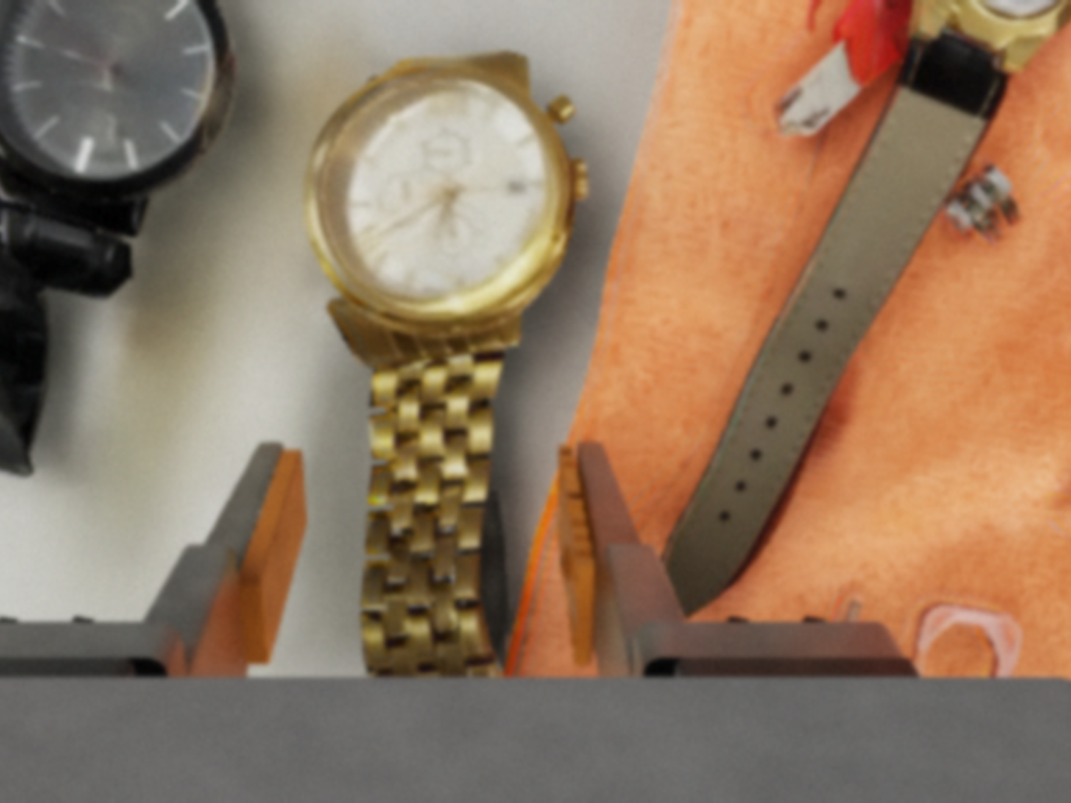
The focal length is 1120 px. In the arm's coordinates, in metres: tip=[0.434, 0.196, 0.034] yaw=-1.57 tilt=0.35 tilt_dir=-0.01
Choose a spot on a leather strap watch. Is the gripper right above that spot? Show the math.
Leather strap watch: pixel (860, 266)
Where the gripper would land: (434, 471)
Offset right in the image ~ 0.077 m
Offset up in the image ~ 0.037 m
Image right, in the arm's axes = (cos(yaw), sin(yaw)) = (cos(-1.57), sin(-1.57)) = (0.001, -1.000)
Image up, in the arm's axes = (-sin(yaw), cos(yaw)) = (1.000, 0.001)
Move = offset right * image right + offset up * image up = 0.077 * (0.001, -1.000) + 0.037 * (1.000, 0.001) = (0.037, -0.077) m
New position = tip + move = (0.434, 0.196) + (0.037, -0.077) = (0.471, 0.119) m
Distance to move = sqrt(0.037**2 + (-0.077)**2) = 0.085 m
Lined up (within 0.02 m)? 0.085 >= 0.02, so no
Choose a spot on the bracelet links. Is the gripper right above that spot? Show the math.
Bracelet links: pixel (974, 190)
Where the gripper would land: (434, 471)
Offset right in the image ~ 0.099 m
Offset up in the image ~ 0.051 m
Image right, in the arm's axes = (cos(yaw), sin(yaw)) = (cos(-1.57), sin(-1.57)) = (0.001, -1.000)
Image up, in the arm's axes = (-sin(yaw), cos(yaw)) = (1.000, 0.001)
Move = offset right * image right + offset up * image up = 0.099 * (0.001, -1.000) + 0.051 * (1.000, 0.001) = (0.051, -0.099) m
New position = tip + move = (0.434, 0.196) + (0.051, -0.099) = (0.485, 0.097) m
Distance to move = sqrt(0.051**2 + (-0.099)**2) = 0.111 m
Lined up (within 0.02 m)? 0.111 >= 0.02, so no
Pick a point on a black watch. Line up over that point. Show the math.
Black watch: pixel (87, 138)
Where the gripper would land: (434, 471)
Offset right in the image ~ -0.058 m
Offset up in the image ~ 0.058 m
Image right, in the arm's axes = (cos(yaw), sin(yaw)) = (cos(-1.57), sin(-1.57)) = (0.001, -1.000)
Image up, in the arm's axes = (-sin(yaw), cos(yaw)) = (1.000, 0.001)
Move = offset right * image right + offset up * image up = -0.058 * (0.001, -1.000) + 0.058 * (1.000, 0.001) = (0.058, 0.058) m
New position = tip + move = (0.434, 0.196) + (0.058, 0.058) = (0.492, 0.254) m
Distance to move = sqrt(0.058**2 + 0.058**2) = 0.082 m
Lined up before the move (within 0.02 m)? 0.082 >= 0.02, so no
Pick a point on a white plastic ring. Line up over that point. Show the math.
White plastic ring: pixel (1011, 637)
Where the gripper would land: (434, 471)
Offset right in the image ~ 0.109 m
Offset up in the image ~ -0.033 m
Image right, in the arm's axes = (cos(yaw), sin(yaw)) = (cos(-1.57), sin(-1.57)) = (0.001, -1.000)
Image up, in the arm's axes = (-sin(yaw), cos(yaw)) = (1.000, 0.001)
Move = offset right * image right + offset up * image up = 0.109 * (0.001, -1.000) + (-0.033) * (1.000, 0.001) = (-0.033, -0.109) m
New position = tip + move = (0.434, 0.196) + (-0.033, -0.109) = (0.401, 0.087) m
Distance to move = sqrt((-0.033)**2 + (-0.109)**2) = 0.114 m
Lined up before the move (within 0.02 m)? 0.114 >= 0.02, so no
